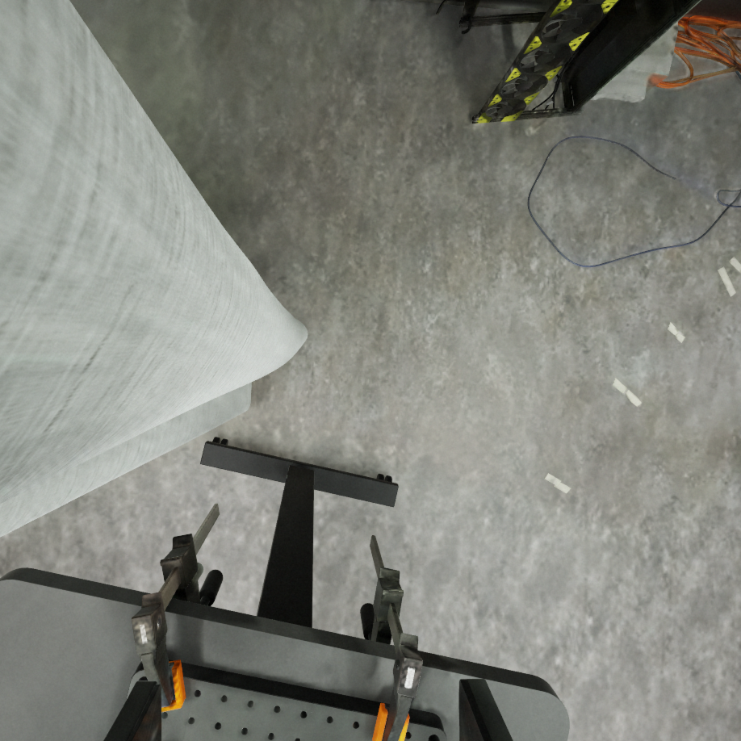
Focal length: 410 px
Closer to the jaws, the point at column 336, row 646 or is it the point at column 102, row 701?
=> The point at column 336, row 646.
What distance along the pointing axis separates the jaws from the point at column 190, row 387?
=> About 6.2 cm.
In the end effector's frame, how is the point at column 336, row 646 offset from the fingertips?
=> 1.0 cm to the right, 19.5 cm down, 28.2 cm forward.
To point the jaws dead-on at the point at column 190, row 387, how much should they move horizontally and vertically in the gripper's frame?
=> 6.2 cm to the left, 8.6 cm up.
